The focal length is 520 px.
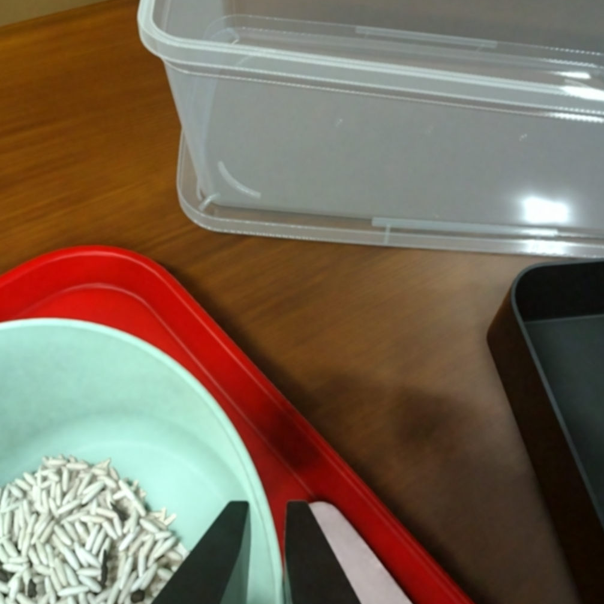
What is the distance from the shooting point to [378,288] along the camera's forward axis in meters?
0.278

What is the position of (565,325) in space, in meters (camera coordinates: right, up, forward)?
(0.140, -0.012, 0.274)

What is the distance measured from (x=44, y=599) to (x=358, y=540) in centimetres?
11.8

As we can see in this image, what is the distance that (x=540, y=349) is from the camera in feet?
0.869

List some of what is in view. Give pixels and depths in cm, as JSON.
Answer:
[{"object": "clear plastic container", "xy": [381, 234], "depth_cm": 28.1}]

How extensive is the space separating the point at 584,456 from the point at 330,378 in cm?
12.2

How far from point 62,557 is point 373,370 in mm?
159

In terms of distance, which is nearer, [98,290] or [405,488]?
[405,488]

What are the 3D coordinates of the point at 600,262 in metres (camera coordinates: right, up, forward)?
(0.141, 0.019, 0.244)

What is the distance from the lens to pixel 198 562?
0.272 ft

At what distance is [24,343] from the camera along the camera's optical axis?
0.118 metres

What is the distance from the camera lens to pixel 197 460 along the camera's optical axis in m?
0.138

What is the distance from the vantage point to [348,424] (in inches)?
9.36

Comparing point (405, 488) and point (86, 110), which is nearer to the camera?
point (405, 488)

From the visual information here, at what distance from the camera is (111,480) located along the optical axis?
0.138 meters

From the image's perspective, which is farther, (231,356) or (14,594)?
(231,356)

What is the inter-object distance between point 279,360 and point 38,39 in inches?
11.41

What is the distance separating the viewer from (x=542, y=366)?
0.260 m
